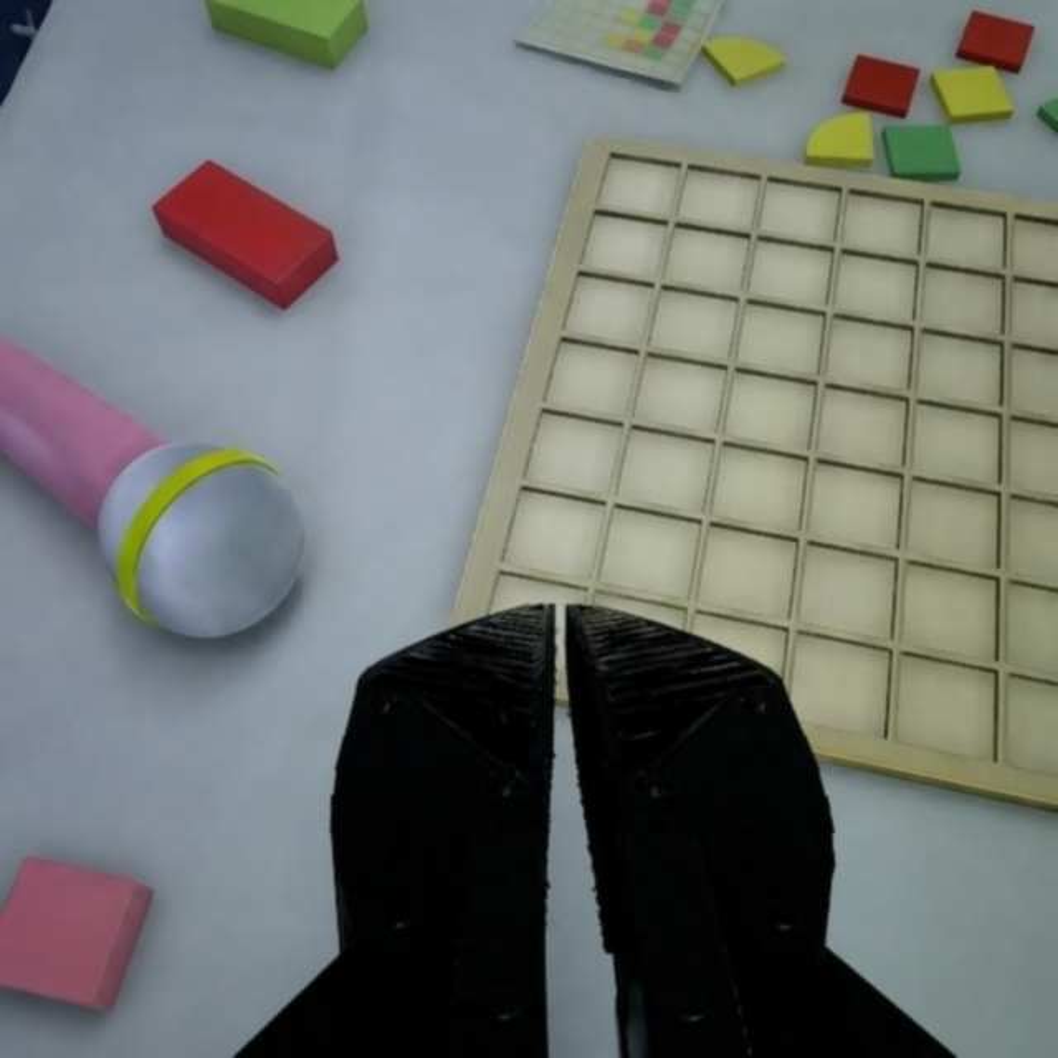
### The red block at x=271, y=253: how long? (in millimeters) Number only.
62

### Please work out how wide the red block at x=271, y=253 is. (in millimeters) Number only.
32

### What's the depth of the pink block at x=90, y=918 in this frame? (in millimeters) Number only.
252

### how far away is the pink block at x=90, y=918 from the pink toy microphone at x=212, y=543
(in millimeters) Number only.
95

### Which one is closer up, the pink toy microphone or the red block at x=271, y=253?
pink toy microphone

